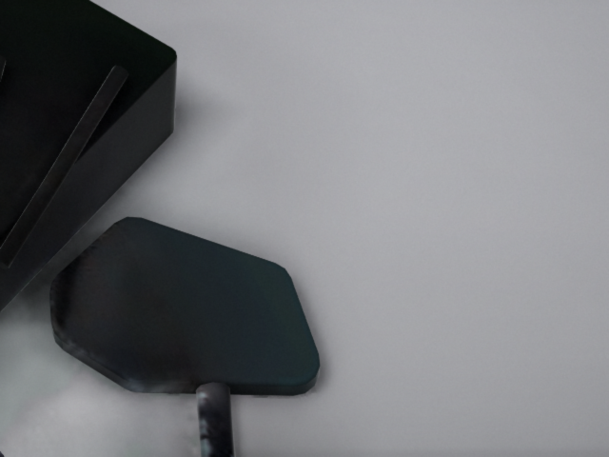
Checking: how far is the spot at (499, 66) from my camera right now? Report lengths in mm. 989 millimeters
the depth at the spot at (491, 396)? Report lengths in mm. 922 millimeters
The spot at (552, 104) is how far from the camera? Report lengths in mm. 982 millimeters
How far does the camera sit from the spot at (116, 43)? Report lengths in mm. 923 millimeters
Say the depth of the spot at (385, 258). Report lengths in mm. 947 millimeters
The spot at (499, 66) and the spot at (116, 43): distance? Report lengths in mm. 165 millimeters
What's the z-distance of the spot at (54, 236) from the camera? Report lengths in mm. 923 millimeters
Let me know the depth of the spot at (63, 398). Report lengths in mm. 916 millimeters
